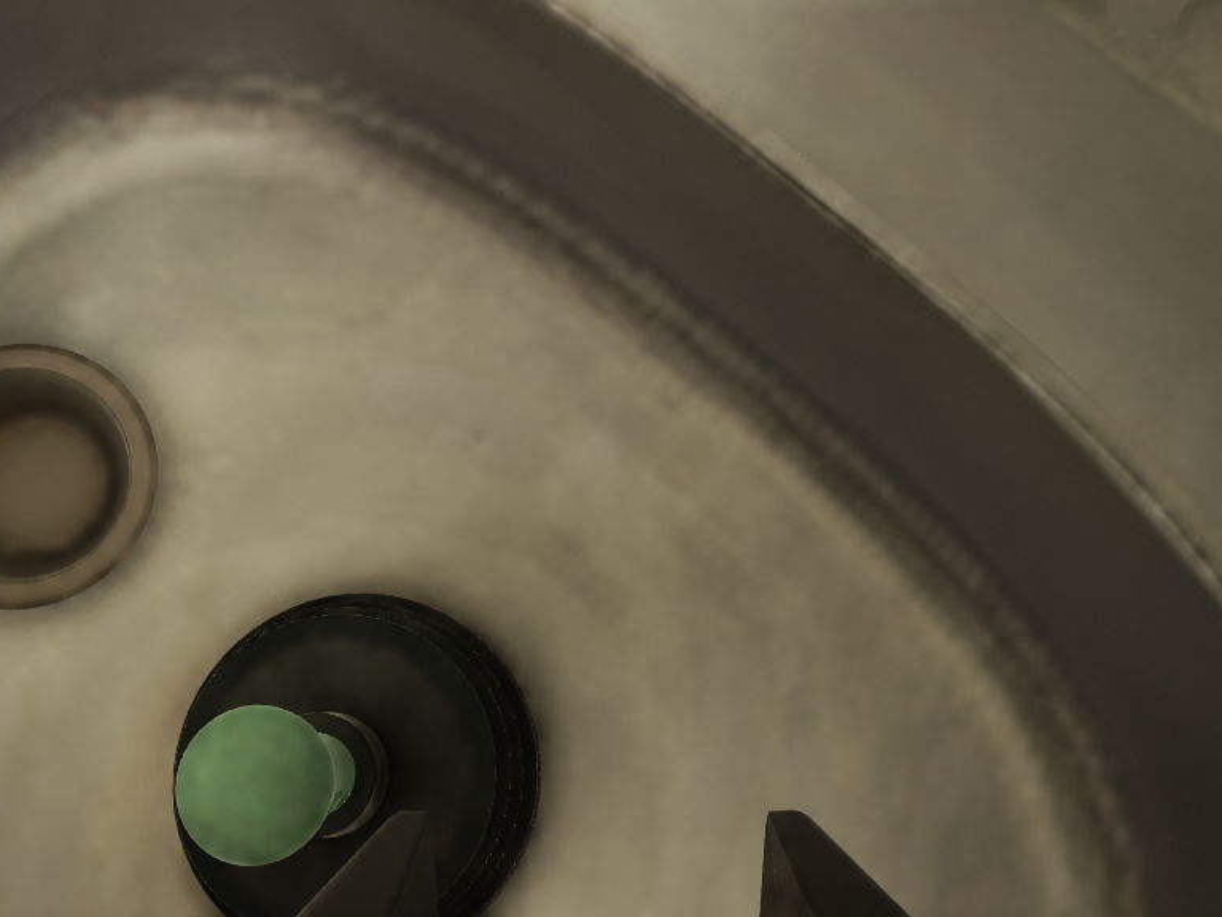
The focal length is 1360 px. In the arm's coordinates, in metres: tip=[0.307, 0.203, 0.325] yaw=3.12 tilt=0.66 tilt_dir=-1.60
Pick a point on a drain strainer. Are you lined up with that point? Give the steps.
Drain strainer: at (19, 500)
Going straight down, the gripper lands at: (578, 805)
Offset right in the image: about -0.151 m
Offset up in the image: about 0.081 m
Image right, in the arm's axes = (cos(yaw), sin(yaw)) = (cos(3.12), sin(3.12)) = (-1.000, 0.022)
Image up, in the arm's axes = (-sin(yaw), cos(yaw)) = (-0.022, -1.000)
Move = offset right * image right + offset up * image up = -0.151 * (-1.000, 0.022) + 0.081 * (-0.022, -1.000) = (0.149, -0.084) m
Target = tip + move = (0.307, 0.203) + (0.149, -0.084) = (0.456, 0.119) m
Length of the move = sqrt(0.149^2 + (-0.084)^2) = 0.171 m
Lined up (within 0.02 m)? 0.171 >= 0.02, so no
